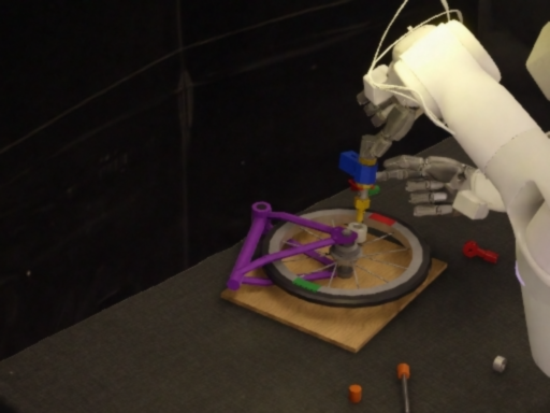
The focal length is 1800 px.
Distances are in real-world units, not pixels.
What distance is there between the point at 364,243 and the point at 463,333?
9.32 inches

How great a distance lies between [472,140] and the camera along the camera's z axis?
2.280 m

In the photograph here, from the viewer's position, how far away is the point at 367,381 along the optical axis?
270.1 centimetres

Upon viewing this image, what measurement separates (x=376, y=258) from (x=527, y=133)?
741mm

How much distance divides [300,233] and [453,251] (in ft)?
0.845

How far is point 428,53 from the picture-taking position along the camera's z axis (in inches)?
91.52

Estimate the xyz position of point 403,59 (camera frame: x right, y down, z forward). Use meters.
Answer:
(0.167, -0.190, 2.343)

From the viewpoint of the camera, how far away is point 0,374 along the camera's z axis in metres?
2.690

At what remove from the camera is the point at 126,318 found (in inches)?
110.93

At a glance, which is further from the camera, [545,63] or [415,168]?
[415,168]

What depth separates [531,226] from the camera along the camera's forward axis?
2249 millimetres

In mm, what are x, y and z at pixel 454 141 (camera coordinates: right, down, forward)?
(329, -119, 3303)

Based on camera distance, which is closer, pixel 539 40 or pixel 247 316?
pixel 539 40

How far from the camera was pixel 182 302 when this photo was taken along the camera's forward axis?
2.860 metres

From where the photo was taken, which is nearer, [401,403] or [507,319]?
[401,403]

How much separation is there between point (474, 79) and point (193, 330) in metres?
0.722

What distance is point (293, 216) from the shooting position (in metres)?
2.938
